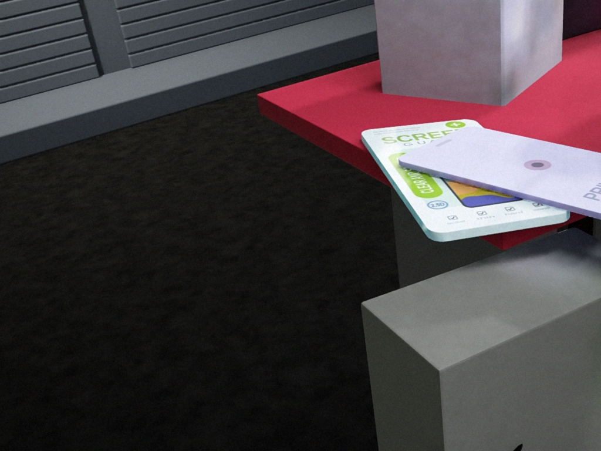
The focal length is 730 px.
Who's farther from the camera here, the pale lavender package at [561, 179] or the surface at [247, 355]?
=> The surface at [247, 355]
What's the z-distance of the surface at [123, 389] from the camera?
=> 2008 mm
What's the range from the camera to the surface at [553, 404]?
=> 366 mm
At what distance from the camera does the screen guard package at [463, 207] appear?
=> 383 mm
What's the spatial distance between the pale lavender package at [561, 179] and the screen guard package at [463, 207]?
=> 56 mm
